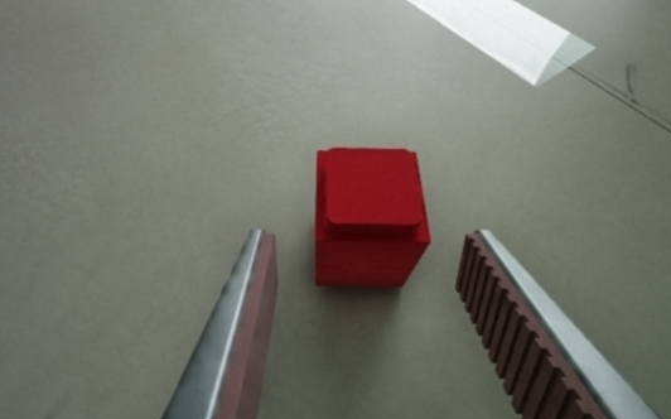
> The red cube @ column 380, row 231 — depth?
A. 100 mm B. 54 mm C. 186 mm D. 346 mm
A. 100 mm
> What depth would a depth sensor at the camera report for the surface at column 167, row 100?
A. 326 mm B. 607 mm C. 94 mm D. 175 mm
D. 175 mm
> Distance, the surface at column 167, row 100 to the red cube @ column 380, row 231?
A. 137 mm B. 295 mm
A. 137 mm
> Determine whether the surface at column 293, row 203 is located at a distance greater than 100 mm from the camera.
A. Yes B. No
A. Yes
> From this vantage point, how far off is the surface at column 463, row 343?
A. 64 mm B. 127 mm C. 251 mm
B. 127 mm
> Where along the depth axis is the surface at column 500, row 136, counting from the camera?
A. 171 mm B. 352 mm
A. 171 mm
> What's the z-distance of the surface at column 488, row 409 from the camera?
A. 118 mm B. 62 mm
A. 118 mm
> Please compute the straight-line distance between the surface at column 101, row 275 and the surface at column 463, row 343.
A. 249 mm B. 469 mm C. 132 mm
C. 132 mm
